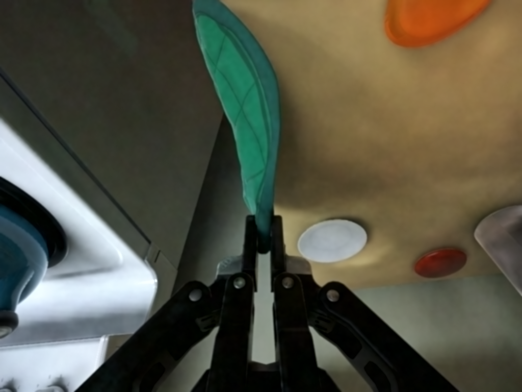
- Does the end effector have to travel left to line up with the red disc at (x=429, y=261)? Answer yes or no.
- No
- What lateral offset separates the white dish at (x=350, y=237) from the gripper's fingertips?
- Right 126mm
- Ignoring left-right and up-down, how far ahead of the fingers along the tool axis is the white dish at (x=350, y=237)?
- Approx. 129mm
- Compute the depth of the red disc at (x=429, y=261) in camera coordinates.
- Approx. 380mm
